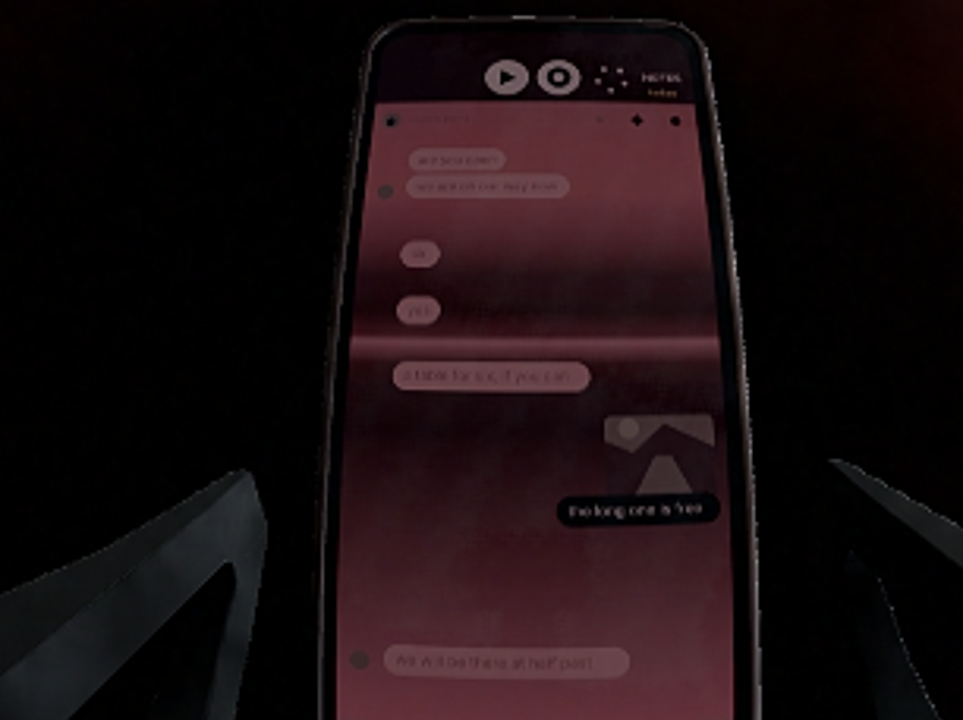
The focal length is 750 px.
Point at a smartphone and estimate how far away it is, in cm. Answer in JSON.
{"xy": [501, 696], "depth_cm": 10.8}
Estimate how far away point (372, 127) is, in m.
0.149
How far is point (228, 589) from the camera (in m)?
0.096
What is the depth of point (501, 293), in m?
0.136
